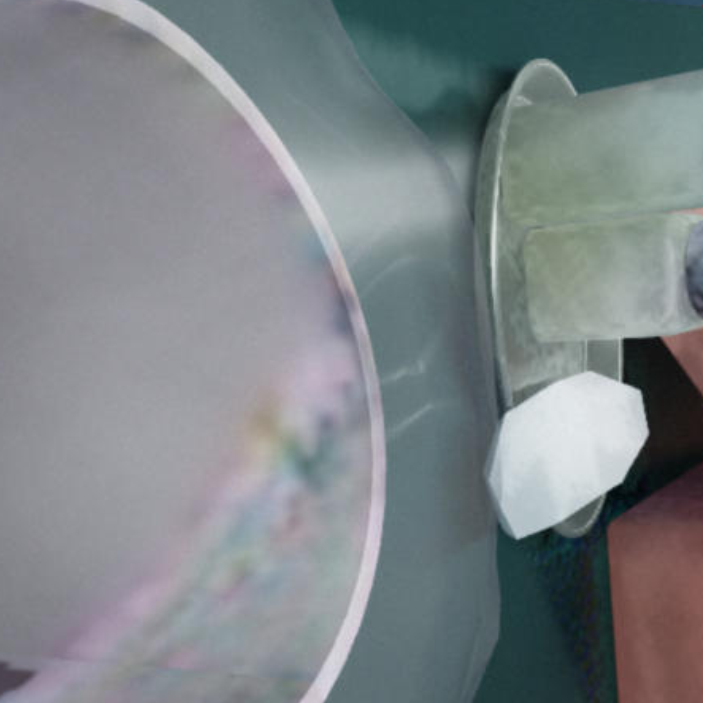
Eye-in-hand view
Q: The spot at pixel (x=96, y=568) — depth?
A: 19.2 cm
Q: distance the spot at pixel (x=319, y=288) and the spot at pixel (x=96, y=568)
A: 6.4 cm
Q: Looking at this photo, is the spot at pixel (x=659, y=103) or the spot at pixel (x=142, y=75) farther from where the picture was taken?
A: the spot at pixel (x=659, y=103)
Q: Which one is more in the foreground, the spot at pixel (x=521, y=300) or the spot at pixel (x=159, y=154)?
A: the spot at pixel (x=159, y=154)
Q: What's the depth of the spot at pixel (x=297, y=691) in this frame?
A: 15.0 cm
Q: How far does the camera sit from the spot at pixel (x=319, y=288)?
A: 17.3 cm
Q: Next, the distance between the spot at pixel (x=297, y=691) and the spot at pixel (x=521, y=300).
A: 36.2 cm
